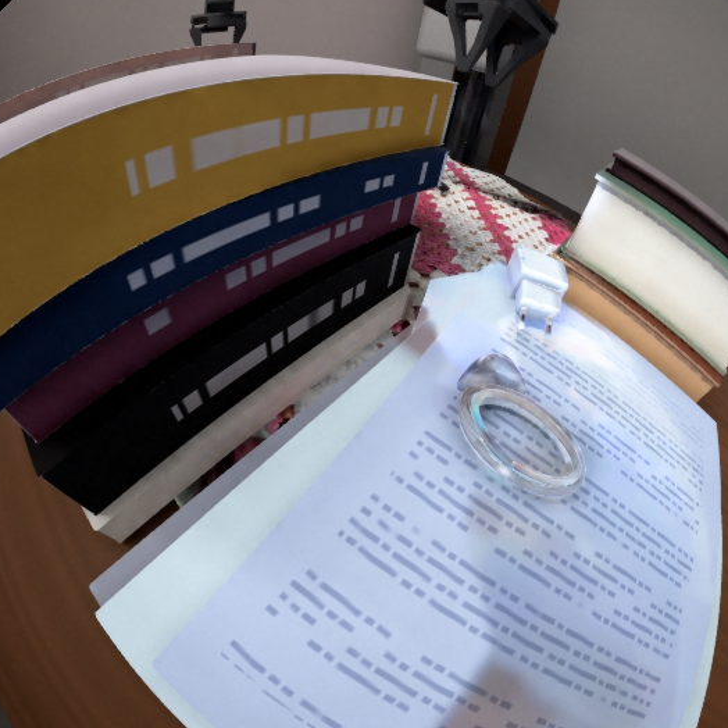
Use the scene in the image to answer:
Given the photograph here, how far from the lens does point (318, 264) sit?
0.562ft

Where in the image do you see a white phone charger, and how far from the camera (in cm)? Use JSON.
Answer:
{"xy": [530, 289], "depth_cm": 18.8}

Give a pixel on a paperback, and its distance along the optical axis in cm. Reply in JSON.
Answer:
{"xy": [154, 402], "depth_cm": 12.1}

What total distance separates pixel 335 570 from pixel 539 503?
8.5cm

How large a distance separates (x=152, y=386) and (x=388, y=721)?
140 mm

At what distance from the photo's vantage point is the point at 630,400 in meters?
0.171

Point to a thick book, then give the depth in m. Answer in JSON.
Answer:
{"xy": [705, 299], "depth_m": 0.164}

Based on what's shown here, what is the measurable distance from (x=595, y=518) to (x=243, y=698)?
152 mm

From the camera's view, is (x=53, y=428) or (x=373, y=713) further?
(x=53, y=428)

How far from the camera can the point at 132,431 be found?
0.118m

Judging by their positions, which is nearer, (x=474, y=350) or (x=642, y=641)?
(x=642, y=641)

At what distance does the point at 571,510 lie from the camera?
126mm

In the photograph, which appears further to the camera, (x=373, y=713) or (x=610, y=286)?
(x=610, y=286)

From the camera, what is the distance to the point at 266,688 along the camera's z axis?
0.249 ft

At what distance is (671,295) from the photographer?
0.598 feet

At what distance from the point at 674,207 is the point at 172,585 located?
13.91 inches

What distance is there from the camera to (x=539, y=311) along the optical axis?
0.607 ft

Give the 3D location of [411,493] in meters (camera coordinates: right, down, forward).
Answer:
(0.017, 0.048, 0.126)

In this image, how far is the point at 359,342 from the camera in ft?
0.731

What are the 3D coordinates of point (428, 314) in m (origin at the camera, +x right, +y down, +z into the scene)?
(0.036, -0.027, 0.196)
